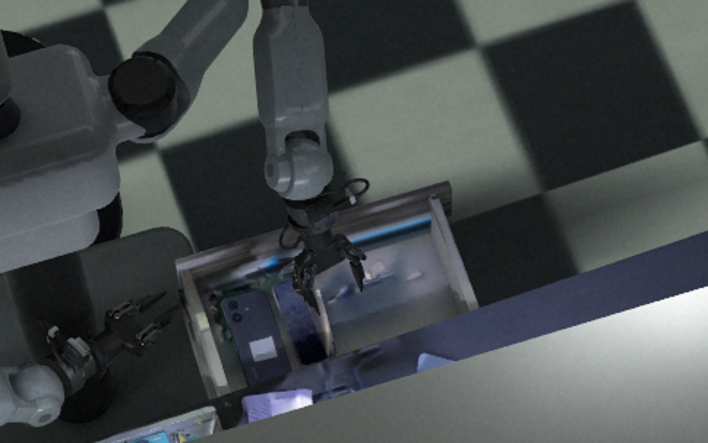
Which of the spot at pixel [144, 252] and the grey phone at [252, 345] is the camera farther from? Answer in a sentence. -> Of the spot at pixel [144, 252] and the grey phone at [252, 345], the more distant from the viewpoint is the spot at pixel [144, 252].
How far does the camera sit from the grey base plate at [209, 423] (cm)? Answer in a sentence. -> The depth of the grey base plate at [209, 423] is 378 centimetres.
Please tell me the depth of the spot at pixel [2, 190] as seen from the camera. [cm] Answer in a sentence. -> Relative to the camera, the spot at pixel [2, 190] sits at a depth of 345 centimetres.
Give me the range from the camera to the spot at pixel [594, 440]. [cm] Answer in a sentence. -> The z-distance from the camera to the spot at pixel [594, 440] is 331 centimetres.
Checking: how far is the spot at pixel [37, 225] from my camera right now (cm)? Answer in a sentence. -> The range from the camera to the spot at pixel [37, 225] is 358 centimetres.
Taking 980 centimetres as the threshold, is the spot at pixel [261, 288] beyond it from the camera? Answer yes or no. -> no
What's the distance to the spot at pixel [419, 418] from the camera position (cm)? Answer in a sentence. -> The distance between the lens and the spot at pixel [419, 418] is 332 centimetres.
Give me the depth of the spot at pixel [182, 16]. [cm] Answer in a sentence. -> From the viewpoint of this photo, the spot at pixel [182, 16] is 355 centimetres away.
